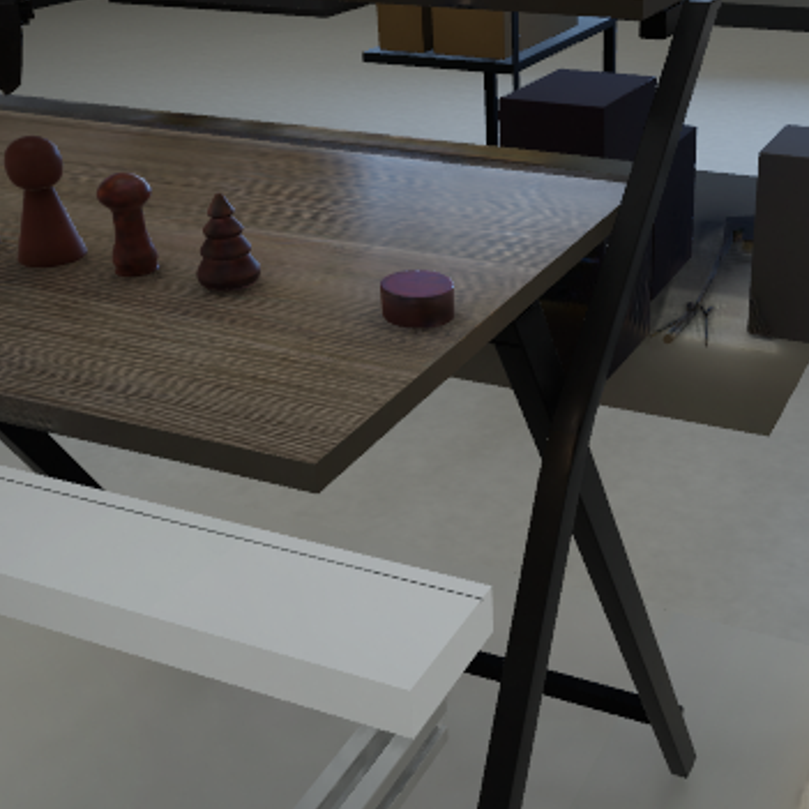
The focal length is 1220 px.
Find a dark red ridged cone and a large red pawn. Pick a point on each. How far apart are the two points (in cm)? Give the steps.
Dark red ridged cone: pixel (215, 273), depth ≈ 66.1 cm
Large red pawn: pixel (33, 171), depth ≈ 68.2 cm
Difference across the image ≈ 12.3 cm
Depth difference = 68.2 - 66.1 = 2.1 cm
Total distance = √(difference across the image² + depth difference²) = √(12.3² + 2.1²) = 12.5 cm
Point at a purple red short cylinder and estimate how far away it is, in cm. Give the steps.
Location: (418, 305)
Edges: (380, 299), (453, 299)
Span in pixels = 453 - 380 = 73 px
True span ≈ 3.8 cm
Distance from the camera = focal length · true span / span in pixels = 1220 · 3.8 / 73 = 63.5 cm
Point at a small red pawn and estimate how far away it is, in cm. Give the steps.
Location: (123, 206)
Edges: (122, 173), (133, 276)
Span in pixels = √((133 - 122)² + (276 - 173)²) = 104 px
True span ≈ 5.8 cm
Distance from the camera = focal length · true span / span in pixels = 1220 · 5.8 / 104 = 68.0 cm
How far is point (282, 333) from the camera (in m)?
0.616
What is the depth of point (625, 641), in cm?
102.3
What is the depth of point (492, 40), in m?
2.264
